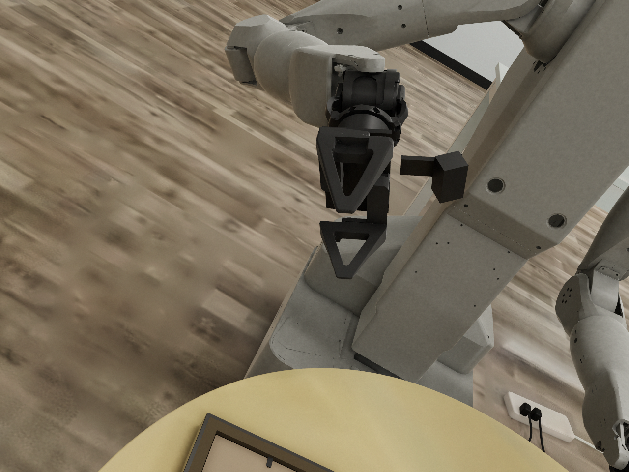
how far is pixel (251, 45) from the white power strip located at (519, 407) in real life
Measure in m.
1.45
Could you tell me how far apart pixel (612, 20) and pixel (481, 355) really are in m?
0.83
I want to know how far pixel (481, 355) is from the camera. Measure in m.
1.42
For the log: distance between pixel (1, 311) and pixel (417, 383) in m?
0.95
In the actual world, pixel (585, 197) is how far from pixel (12, 305) in m?
1.20
How far away from the viewer does the white power strip located at (519, 407) sit in m?
1.85
Need to know the nearer one: pixel (12, 305) or pixel (612, 20).
pixel (612, 20)
If you measured from the camera, would pixel (417, 383) or pixel (585, 197) be closer?
pixel (585, 197)
